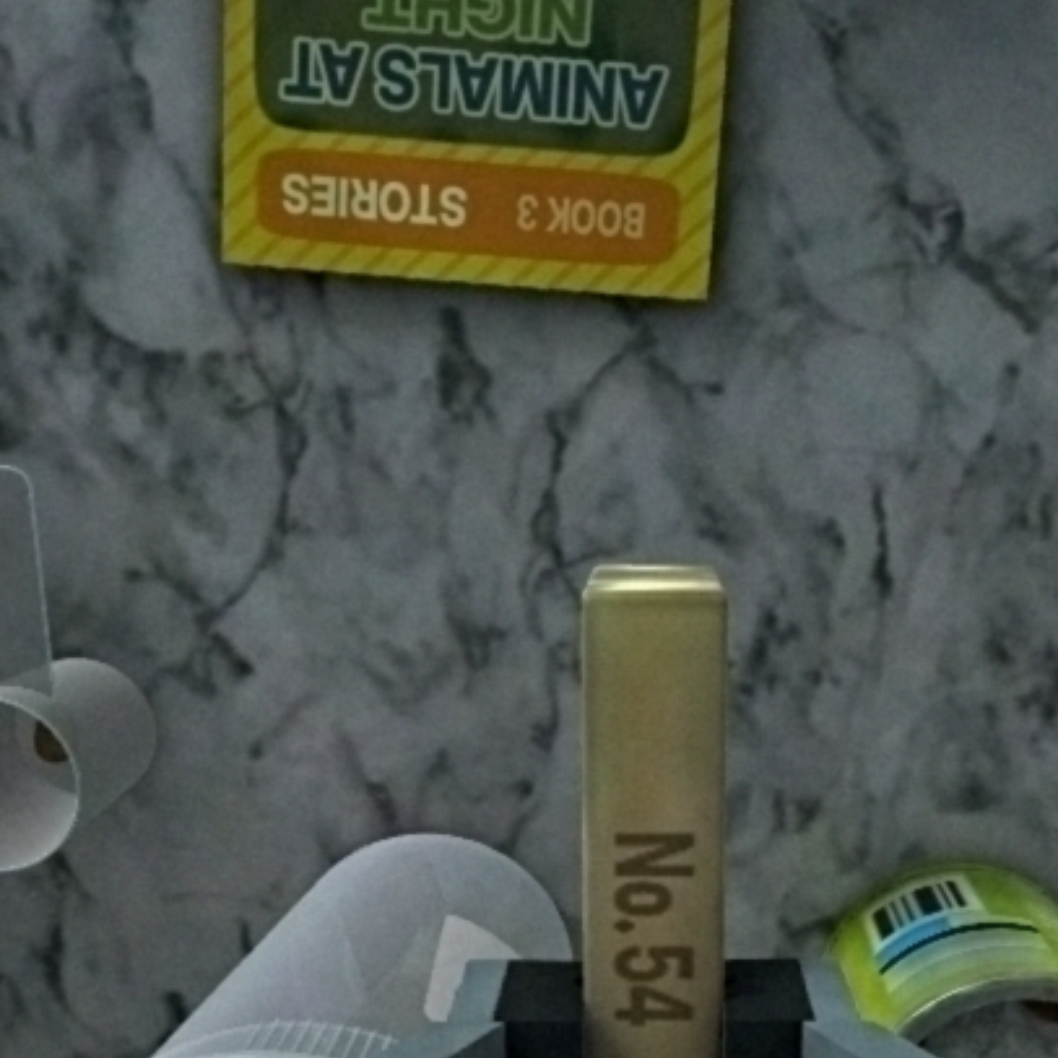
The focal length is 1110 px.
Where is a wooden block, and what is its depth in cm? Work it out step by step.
Location: (643, 661)
Edge pixels: (582, 848), (724, 848)
Size in pixels = 724 - 582 = 142 px
Physical size ~ 1.5 cm
Distance from the camera = focal length * physical size / size in pixels = 1110 * 1.5 / 142 = 11.7 cm
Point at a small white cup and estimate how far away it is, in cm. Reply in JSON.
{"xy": [11, 801], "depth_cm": 31.3}
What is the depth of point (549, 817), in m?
0.328
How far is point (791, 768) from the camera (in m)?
0.325
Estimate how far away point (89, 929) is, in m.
0.336
